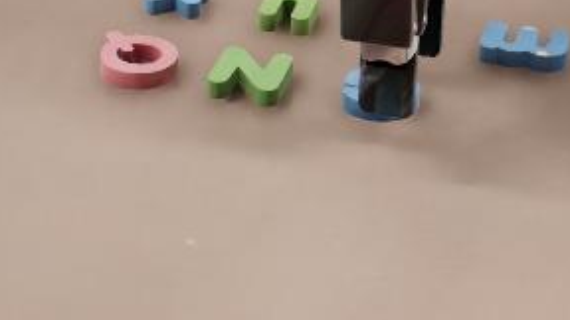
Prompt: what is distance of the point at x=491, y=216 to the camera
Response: roughly 33.7in

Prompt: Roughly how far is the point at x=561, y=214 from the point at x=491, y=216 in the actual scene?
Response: roughly 1.1in

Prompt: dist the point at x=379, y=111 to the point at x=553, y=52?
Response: roughly 4.1in

